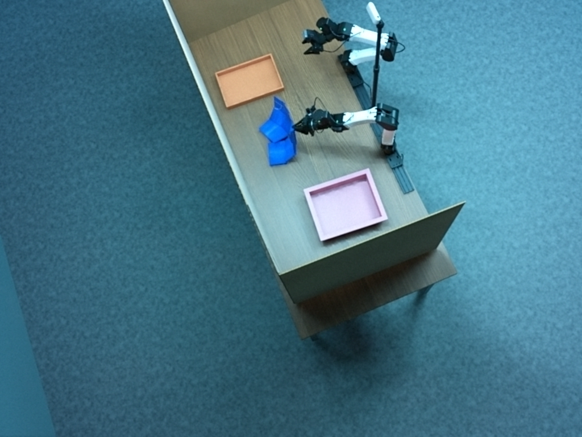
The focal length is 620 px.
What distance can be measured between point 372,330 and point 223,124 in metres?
1.511

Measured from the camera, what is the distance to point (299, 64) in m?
3.455

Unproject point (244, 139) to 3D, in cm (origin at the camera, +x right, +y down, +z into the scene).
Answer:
(-25.3, -42.8, 336.0)

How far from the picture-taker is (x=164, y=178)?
4144 millimetres

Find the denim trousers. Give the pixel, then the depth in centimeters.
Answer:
(279, 124), 333.8 centimeters

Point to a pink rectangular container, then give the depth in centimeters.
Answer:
(365, 206), 319.7 centimeters

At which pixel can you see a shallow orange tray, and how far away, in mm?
(249, 83), 3444 mm

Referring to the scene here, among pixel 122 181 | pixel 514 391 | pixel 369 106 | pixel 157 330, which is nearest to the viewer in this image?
pixel 369 106

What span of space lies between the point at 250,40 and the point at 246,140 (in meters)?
0.606

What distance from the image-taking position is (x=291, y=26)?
3.525m

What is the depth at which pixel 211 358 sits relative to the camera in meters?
3.794

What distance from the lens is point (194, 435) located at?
368.1 cm

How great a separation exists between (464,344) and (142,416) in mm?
1964

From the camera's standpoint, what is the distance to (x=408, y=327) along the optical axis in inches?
147.58

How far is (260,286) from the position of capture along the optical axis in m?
3.891

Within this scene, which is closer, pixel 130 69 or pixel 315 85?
pixel 315 85

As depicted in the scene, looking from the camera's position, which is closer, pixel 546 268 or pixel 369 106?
pixel 369 106

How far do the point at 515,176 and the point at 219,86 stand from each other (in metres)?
1.942

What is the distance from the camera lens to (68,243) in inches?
160.41

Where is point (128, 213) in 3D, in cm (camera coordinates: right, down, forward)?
(-107.1, -3.6, 409.8)
